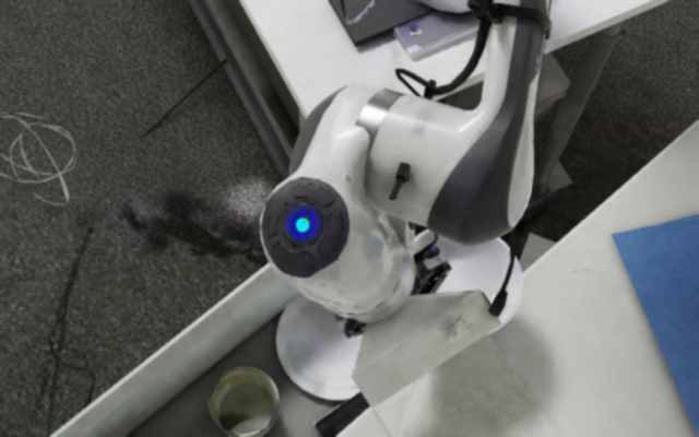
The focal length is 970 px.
Q1. When you look at this photo, can you tell me which of the two, the spot at pixel (x=590, y=275) or the spot at pixel (x=10, y=370), is positioned farther away from the camera that took it?
A1. spot at pixel (x=10, y=370)

Q2. Depth reading at the cup near (x=243, y=393)? Use feet. Just the number.
A2. 4.1

Q3. Let me know the depth of the spot at pixel (x=131, y=200). Use feet. Just the number.
A3. 7.0

